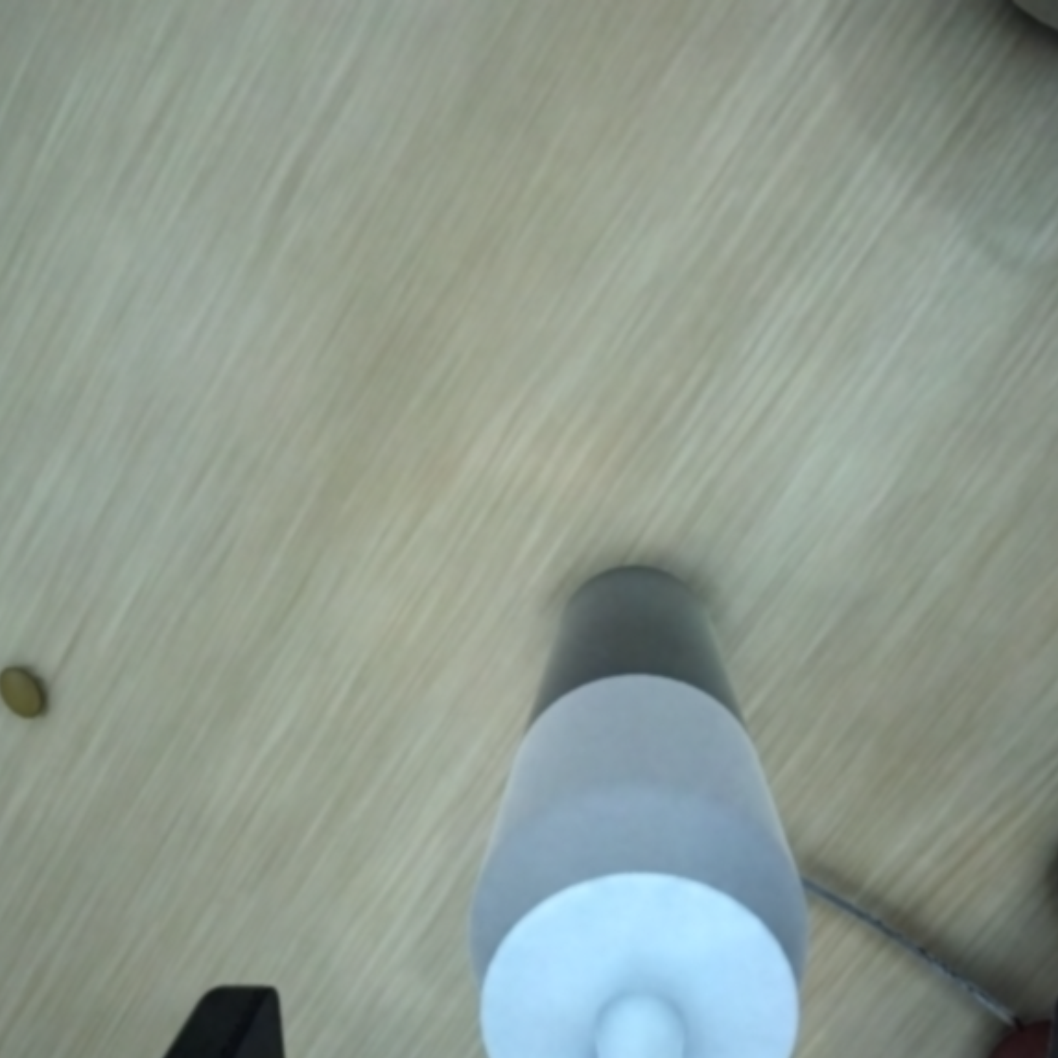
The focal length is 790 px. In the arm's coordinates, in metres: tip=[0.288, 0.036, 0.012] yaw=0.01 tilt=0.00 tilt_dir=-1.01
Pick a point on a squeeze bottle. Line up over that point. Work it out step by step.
Squeeze bottle: at (644, 664)
Going straight down, the gripper lands at: (657, 951)
Offset right in the picture: about -0.001 m
Offset up in the picture: about 0.022 m
Picture right, in the arm's axes = (cos(yaw), sin(yaw)) = (cos(0.01), sin(0.01)) = (1.000, 0.010)
Picture up, in the arm's axes = (-sin(yaw), cos(yaw)) = (-0.010, 1.000)
Move = offset right * picture right + offset up * picture up = -0.001 * (1.000, 0.010) + 0.022 * (-0.010, 1.000) = (-0.001, 0.022) m
New position = tip + move = (0.288, 0.036) + (-0.001, 0.022) = (0.287, 0.058) m
Distance to move = sqrt((-0.001)^2 + 0.022^2) = 0.022 m
Lined up before the move (within 0.02 m)? 0.022 >= 0.02, so no
